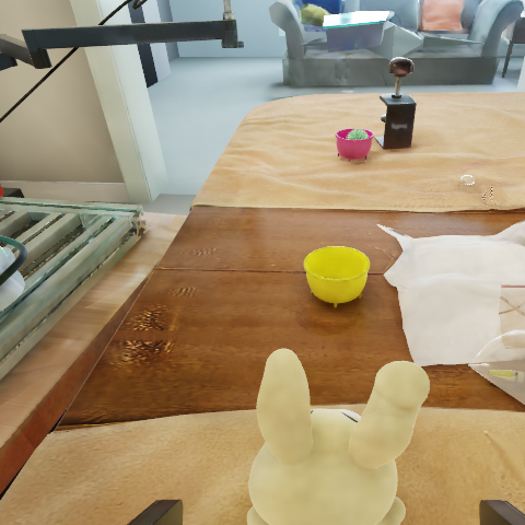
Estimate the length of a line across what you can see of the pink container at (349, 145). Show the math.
Actual size ≈ 5.4 cm
Endpoints: (336, 145), (371, 145)
Size in pixels = 371 − 336 = 35 px
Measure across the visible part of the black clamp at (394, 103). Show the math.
Actual size ≈ 5.1 cm
Endpoints: (382, 102), (415, 106)
Size in pixels = √((415 − 382)² + (106 − 102)²) = 33 px
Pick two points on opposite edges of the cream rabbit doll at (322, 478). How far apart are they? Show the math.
Actual size ≈ 5.8 cm
Endpoints: (252, 465), (395, 493)
Size in pixels = √((395 − 252)² + (493 − 465)²) = 146 px
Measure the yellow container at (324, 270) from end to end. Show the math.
Actual size ≈ 5.5 cm
Endpoints: (306, 276), (367, 276)
Size in pixels = 367 − 306 = 61 px
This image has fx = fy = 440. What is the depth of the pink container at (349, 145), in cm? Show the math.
Depth = focal length × actual size ÷ size in pixels = 440 × 5.4 ÷ 35 = 67.9 cm
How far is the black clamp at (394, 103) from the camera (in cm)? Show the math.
Depth = focal length × actual size ÷ size in pixels = 440 × 5.1 ÷ 33 = 68.0 cm
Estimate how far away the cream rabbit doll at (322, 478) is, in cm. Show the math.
Depth = focal length × actual size ÷ size in pixels = 440 × 5.8 ÷ 146 = 17.5 cm
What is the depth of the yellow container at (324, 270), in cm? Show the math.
Depth = focal length × actual size ÷ size in pixels = 440 × 5.5 ÷ 61 = 39.7 cm
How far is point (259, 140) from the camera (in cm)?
78.2
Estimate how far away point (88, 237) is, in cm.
53.9
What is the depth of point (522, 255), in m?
0.45
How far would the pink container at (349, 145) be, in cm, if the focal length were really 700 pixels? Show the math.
Depth = focal length × actual size ÷ size in pixels = 700 × 5.4 ÷ 35 = 108.0 cm
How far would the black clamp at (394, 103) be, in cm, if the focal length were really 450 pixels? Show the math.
Depth = focal length × actual size ÷ size in pixels = 450 × 5.1 ÷ 33 = 69.5 cm
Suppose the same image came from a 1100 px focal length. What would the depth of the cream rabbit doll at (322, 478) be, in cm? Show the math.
Depth = focal length × actual size ÷ size in pixels = 1100 × 5.8 ÷ 146 = 43.7 cm
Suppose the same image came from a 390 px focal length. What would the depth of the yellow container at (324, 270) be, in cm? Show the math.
Depth = focal length × actual size ÷ size in pixels = 390 × 5.5 ÷ 61 = 35.2 cm
